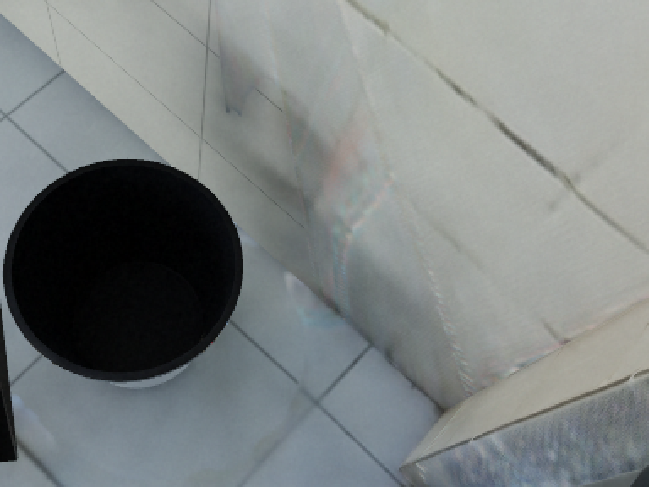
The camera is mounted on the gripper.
Estimate how far from the lens the black bucket at [83, 288] is. Tell me briefly. -> About 1295 mm.
Estimate how far from the lens the spot at [17, 279] is. Tell me briefly. -> About 1029 mm.
Estimate how far from the lens the spot at [90, 215] is. Tell me briefly. -> About 1164 mm.
Estimate how far from the lens the spot at [141, 212] is. Tell me briefly. -> About 1197 mm.
Estimate how far from the lens the spot at [97, 283] is. Tell me briefly. -> About 1311 mm.
